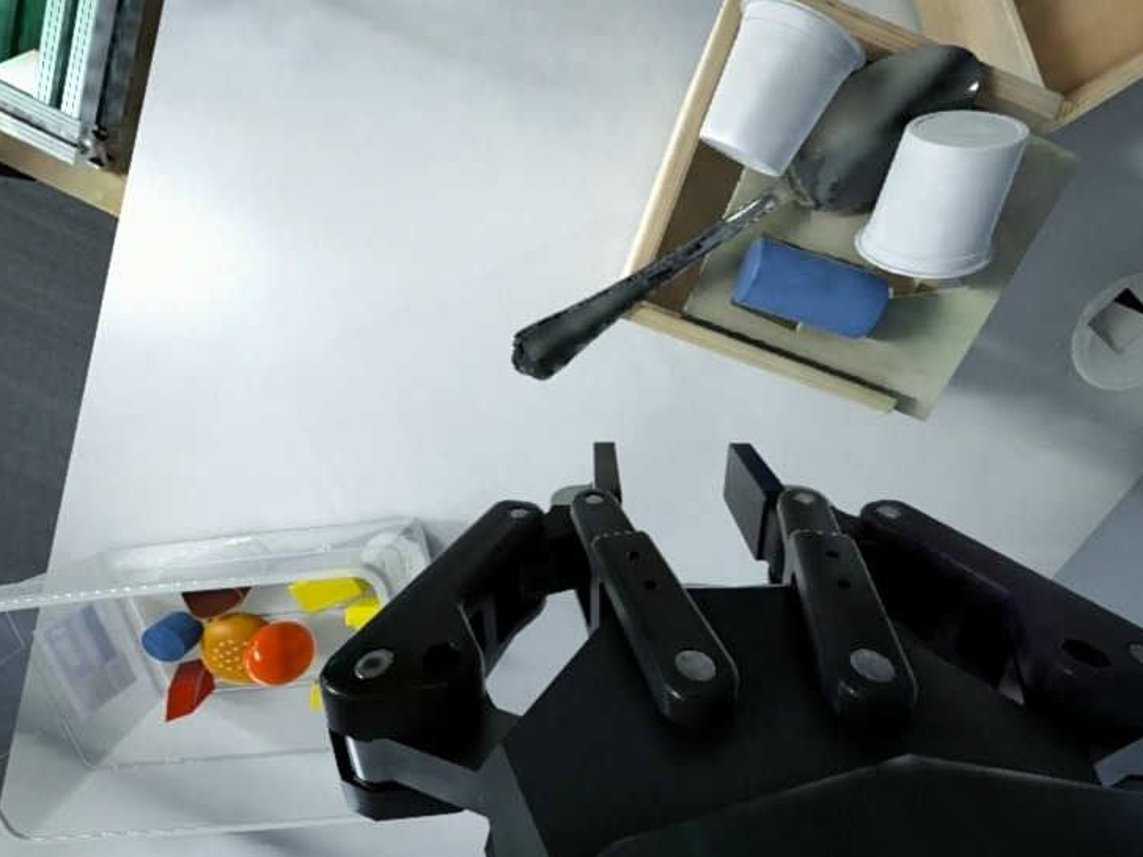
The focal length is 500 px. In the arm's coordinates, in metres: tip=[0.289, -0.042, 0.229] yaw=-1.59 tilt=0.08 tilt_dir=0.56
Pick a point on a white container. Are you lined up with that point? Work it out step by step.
White container: at (802, 66)
Going straight down, the gripper lands at: (638, 368)
Error right in the picture ≈ 0.044 m
Error up in the picture ≈ 0.135 m
Picture right, in the arm's axes = (cos(yaw), sin(yaw)) = (cos(-1.59), sin(-1.59)) = (-0.019, -1.000)
Picture up, in the arm's axes = (-sin(yaw), cos(yaw)) = (1.000, -0.019)
Move = error right · picture right + error up · picture up = 0.044 · (-0.019, -1.000) + 0.135 · (1.000, -0.019) = (0.134, -0.047) m
Goal = tip + move = (0.289, -0.042) + (0.134, -0.047) = (0.423, -0.089) m
Distance to move = √(0.134² + (-0.047)²) = 0.142 m
Lined up (within 0.02 m)? 0.142 ≥ 0.02, so no
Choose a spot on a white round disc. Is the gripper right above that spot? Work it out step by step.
White round disc: at (1128, 332)
Going straight down, the gripper lands at: (638, 368)
Error right in the picture ≈ 0.352 m
Error up in the picture ≈ 0.032 m
Picture right, in the arm's axes = (cos(yaw), sin(yaw)) = (cos(-1.59), sin(-1.59)) = (-0.019, -1.000)
Picture up, in the arm's axes = (-sin(yaw), cos(yaw)) = (1.000, -0.019)
Move = error right · picture right + error up · picture up = 0.352 · (-0.019, -1.000) + 0.032 · (1.000, -0.019) = (0.025, -0.353) m
Goal = tip + move = (0.289, -0.042) + (0.025, -0.353) = (0.314, -0.395) m
Distance to move = √(0.025² + (-0.353)²) = 0.354 m
Lined up (within 0.02 m)? 0.354 ≥ 0.02, so no
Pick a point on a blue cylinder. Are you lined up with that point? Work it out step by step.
Blue cylinder: at (845, 304)
Going straight down, the gripper lands at: (638, 368)
Error right in the picture ≈ 0.077 m
Error up in the picture ≈ 0.054 m
Picture right, in the arm's axes = (cos(yaw), sin(yaw)) = (cos(-1.59), sin(-1.59)) = (-0.019, -1.000)
Picture up, in the arm's axes = (-sin(yaw), cos(yaw)) = (1.000, -0.019)
Move = error right · picture right + error up · picture up = 0.077 · (-0.019, -1.000) + 0.054 · (1.000, -0.019) = (0.053, -0.078) m
Goal = tip + move = (0.289, -0.042) + (0.053, -0.078) = (0.342, -0.120) m
Distance to move = √(0.053² + (-0.078)²) = 0.094 m
Lined up (within 0.02 m)? 0.094 ≥ 0.02, so no
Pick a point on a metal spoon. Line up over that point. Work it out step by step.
Metal spoon: at (867, 145)
Going straight down, the gripper lands at: (638, 368)
Error right in the picture ≈ 0.088 m
Error up in the picture ≈ 0.120 m
Picture right, in the arm's axes = (cos(yaw), sin(yaw)) = (cos(-1.59), sin(-1.59)) = (-0.019, -1.000)
Picture up, in the arm's axes = (-sin(yaw), cos(yaw)) = (1.000, -0.019)
Move = error right · picture right + error up · picture up = 0.088 · (-0.019, -1.000) + 0.120 · (1.000, -0.019) = (0.118, -0.090) m
Goal = tip + move = (0.289, -0.042) + (0.118, -0.090) = (0.407, -0.132) m
Distance to move = √(0.118² + (-0.090)²) = 0.148 m
Lined up before the move (within 0.02 m)? 0.148 ≥ 0.02, so no
